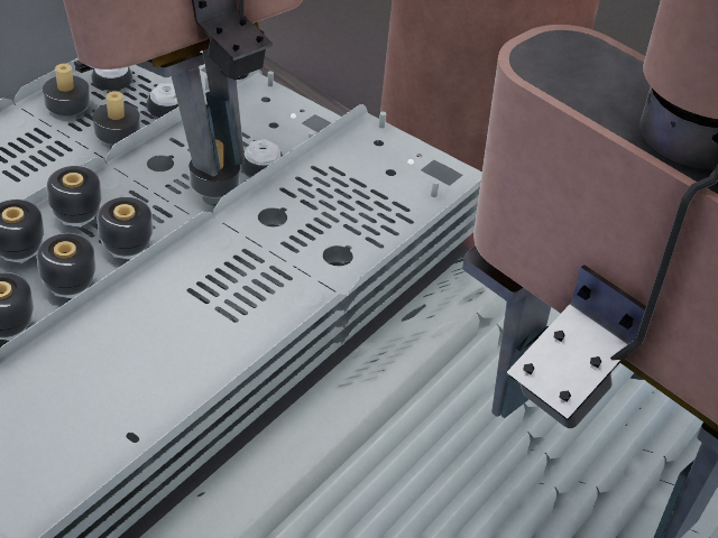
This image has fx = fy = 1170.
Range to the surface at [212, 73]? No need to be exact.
70 cm.

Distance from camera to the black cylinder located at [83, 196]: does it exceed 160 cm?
no

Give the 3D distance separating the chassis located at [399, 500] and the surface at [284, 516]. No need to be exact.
About 5 cm, straight-line.

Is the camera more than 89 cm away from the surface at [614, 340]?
no

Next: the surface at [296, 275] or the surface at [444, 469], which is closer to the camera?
Pretty sure it's the surface at [444, 469].

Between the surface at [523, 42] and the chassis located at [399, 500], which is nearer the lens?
That would be the surface at [523, 42].

